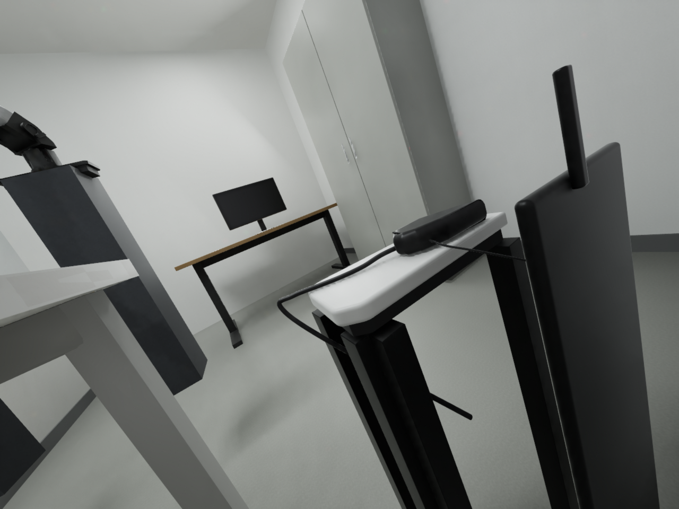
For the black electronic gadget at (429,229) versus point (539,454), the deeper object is point (539,454).
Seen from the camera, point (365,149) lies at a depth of 1.47 metres.
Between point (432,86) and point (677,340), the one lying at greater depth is point (432,86).
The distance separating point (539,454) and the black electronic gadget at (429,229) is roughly 0.48 metres.
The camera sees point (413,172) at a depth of 1.25 metres.
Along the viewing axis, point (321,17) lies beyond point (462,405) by 0.60 metres.
